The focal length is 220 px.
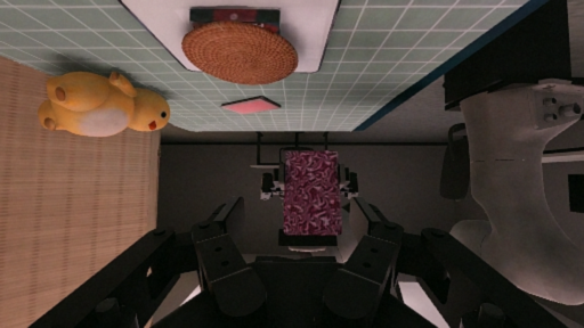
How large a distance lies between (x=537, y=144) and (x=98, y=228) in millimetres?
1253

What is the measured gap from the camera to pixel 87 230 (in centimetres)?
77.3

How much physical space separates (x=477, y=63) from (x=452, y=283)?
560 mm

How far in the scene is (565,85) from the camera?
39.7 cm

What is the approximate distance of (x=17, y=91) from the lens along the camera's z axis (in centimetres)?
68.0

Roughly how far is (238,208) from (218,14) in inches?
8.23

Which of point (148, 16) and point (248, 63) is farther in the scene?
point (248, 63)

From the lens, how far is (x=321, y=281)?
0.072 m

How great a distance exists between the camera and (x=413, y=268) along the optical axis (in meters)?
0.098

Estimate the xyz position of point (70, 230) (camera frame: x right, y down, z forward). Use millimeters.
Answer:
(-752, 226, 746)

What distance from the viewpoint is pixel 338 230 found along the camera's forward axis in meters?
0.210

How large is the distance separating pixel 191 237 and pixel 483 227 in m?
0.619

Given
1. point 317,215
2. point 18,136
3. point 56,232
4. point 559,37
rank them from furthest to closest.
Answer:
point 56,232
point 18,136
point 559,37
point 317,215

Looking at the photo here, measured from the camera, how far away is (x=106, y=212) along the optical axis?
0.808 meters

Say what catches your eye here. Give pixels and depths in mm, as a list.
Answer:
- yellow plush toy (75, 108): 348 mm
- brown woven round placemat (208, 42): 255 mm

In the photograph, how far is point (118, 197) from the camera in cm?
83.0

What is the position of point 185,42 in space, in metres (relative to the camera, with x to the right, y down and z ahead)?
(-0.124, -0.141, 0.256)

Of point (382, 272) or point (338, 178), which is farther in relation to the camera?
point (338, 178)
